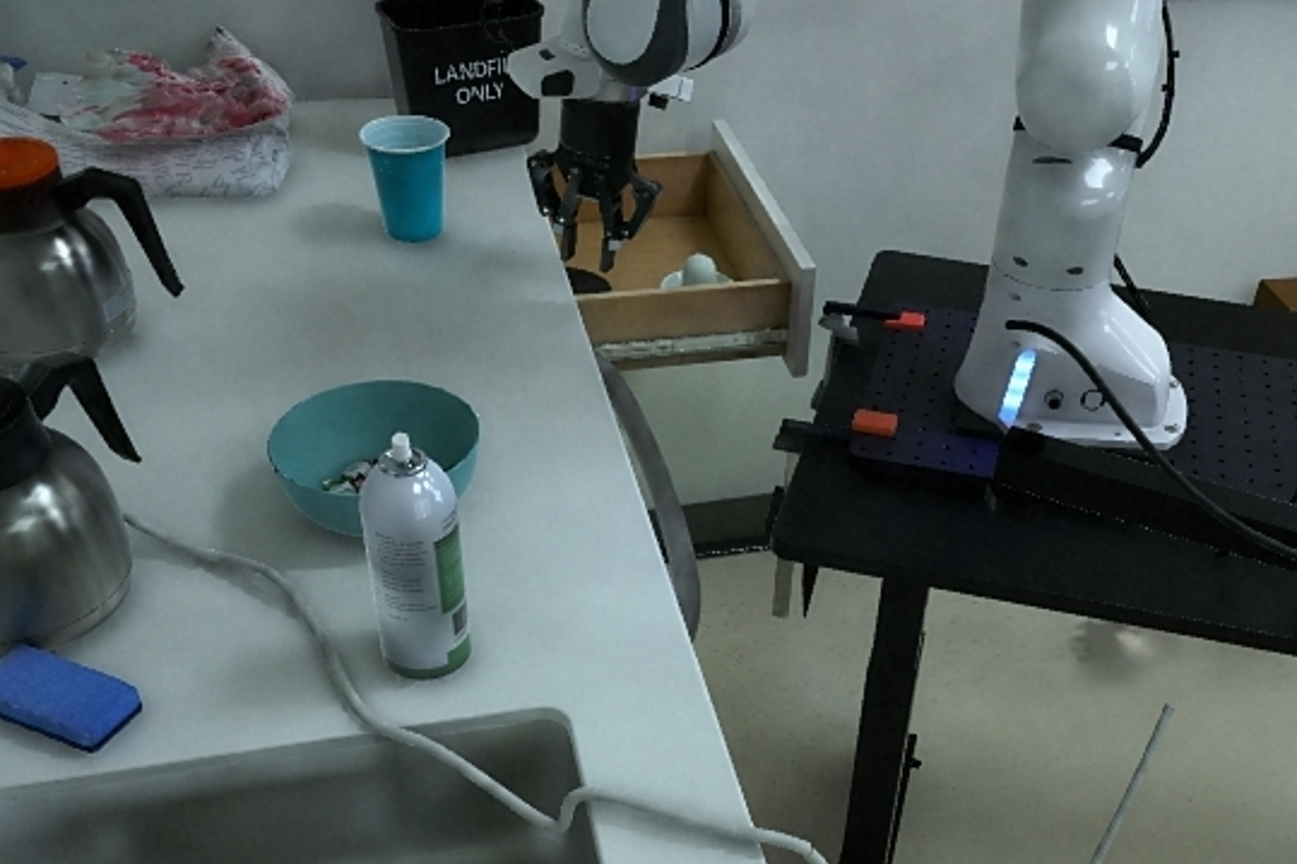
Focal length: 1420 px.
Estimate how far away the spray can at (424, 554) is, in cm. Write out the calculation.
Real size: about 6.5 cm
Opposite edges: (368, 563), (461, 549)
Apparent size = sqrt((461 - 368)^2 + (563 - 549)^2) = 94 px
Distance = focal length * real size / apparent size = 1420 * 6.5 / 94 = 98.2 cm
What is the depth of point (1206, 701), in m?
2.32
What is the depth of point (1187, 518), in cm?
68.2
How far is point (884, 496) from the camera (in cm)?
129.4
